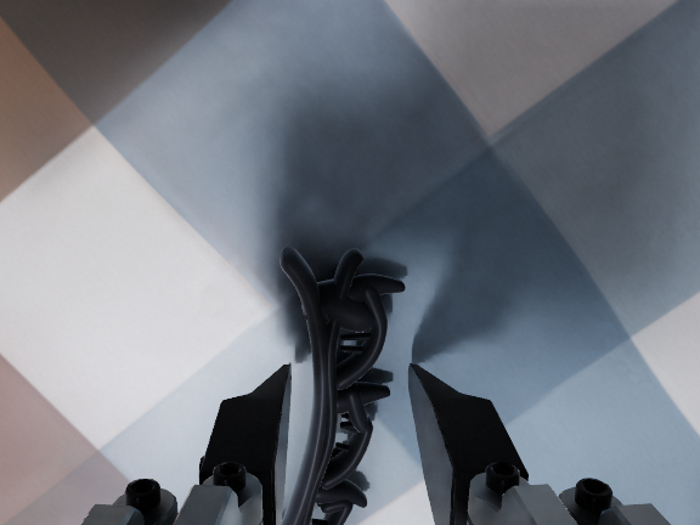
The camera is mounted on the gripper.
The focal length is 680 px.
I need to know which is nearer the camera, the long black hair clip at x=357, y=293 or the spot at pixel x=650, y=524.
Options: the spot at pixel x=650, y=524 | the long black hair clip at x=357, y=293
the spot at pixel x=650, y=524

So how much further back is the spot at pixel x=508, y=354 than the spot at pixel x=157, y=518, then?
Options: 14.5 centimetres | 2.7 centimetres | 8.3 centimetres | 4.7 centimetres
8.3 centimetres

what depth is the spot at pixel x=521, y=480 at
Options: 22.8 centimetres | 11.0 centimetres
11.0 centimetres

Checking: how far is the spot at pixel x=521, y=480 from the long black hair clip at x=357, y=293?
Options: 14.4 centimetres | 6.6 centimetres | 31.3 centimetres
6.6 centimetres

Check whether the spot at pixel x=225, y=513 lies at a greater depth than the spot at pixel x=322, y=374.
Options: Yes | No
No

